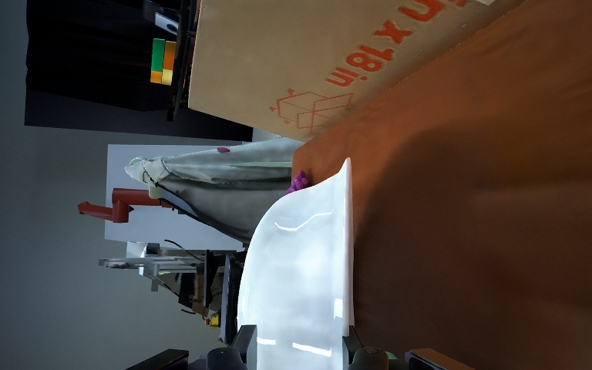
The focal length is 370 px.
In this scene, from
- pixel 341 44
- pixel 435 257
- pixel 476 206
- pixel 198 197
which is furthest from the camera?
pixel 198 197

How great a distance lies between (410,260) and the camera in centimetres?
27.3

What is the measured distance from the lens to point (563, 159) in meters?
0.170

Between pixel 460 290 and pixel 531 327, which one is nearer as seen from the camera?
pixel 531 327

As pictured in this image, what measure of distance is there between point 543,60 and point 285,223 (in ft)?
0.515

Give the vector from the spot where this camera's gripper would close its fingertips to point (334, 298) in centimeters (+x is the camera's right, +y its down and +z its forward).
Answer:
(1.7, -2.5, -0.7)

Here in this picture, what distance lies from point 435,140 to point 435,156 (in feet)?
0.035

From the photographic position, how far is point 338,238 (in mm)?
181

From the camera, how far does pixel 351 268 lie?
1.168ft

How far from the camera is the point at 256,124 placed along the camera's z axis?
0.538m

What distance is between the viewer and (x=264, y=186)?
3.890 feet

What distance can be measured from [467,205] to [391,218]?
3.22 inches

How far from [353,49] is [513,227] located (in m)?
0.183

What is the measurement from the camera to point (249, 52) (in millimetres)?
336

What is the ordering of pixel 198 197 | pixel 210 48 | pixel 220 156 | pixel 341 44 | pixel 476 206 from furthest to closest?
pixel 220 156 → pixel 198 197 → pixel 210 48 → pixel 341 44 → pixel 476 206

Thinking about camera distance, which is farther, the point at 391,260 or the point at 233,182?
the point at 233,182

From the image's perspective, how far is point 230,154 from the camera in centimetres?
115.5

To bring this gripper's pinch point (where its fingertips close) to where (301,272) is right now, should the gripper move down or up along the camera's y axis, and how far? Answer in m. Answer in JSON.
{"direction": "up", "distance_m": 0.033}

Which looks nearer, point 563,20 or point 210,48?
point 563,20

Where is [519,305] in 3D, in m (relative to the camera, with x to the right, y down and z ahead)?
(0.114, 0.061, 0.187)

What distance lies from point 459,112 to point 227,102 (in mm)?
311

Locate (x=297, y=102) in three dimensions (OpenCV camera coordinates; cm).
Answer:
(0.2, -9.6, 42.5)

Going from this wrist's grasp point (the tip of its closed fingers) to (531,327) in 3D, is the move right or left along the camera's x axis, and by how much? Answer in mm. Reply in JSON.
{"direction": "right", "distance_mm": 115}

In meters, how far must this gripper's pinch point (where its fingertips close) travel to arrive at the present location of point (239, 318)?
0.047

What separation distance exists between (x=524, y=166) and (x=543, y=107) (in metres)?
0.030

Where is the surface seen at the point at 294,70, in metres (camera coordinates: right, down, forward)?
(-0.001, -0.110, 0.353)

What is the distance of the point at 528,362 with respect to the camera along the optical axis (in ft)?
0.592
